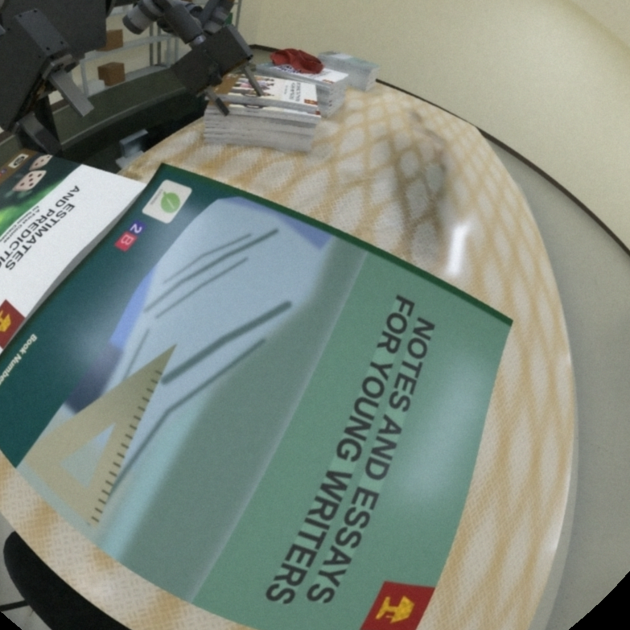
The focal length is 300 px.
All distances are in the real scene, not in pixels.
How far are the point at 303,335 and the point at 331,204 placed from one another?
19.66 inches

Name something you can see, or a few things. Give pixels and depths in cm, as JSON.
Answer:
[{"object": "green textbook", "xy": [203, 375], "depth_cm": 14.0}]

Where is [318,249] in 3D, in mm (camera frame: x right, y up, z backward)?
(2, 39, -176)

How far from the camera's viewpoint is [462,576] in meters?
0.28

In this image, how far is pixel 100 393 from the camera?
0.12 metres

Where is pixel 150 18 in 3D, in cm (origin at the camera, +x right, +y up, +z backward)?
(-31.1, 56.5, -31.6)

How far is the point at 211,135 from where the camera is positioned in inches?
24.29

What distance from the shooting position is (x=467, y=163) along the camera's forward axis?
0.94 m

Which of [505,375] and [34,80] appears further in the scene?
[505,375]

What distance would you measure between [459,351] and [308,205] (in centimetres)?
48.5

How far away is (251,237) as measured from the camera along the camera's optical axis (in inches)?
6.90

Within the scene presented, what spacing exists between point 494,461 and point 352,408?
0.40 meters

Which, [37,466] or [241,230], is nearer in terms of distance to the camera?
[37,466]

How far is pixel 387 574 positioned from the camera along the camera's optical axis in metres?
0.11

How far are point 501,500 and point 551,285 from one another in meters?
0.61

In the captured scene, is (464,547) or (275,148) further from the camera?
(275,148)

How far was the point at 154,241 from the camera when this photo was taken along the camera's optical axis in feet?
0.55

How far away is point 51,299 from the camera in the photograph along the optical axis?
135mm
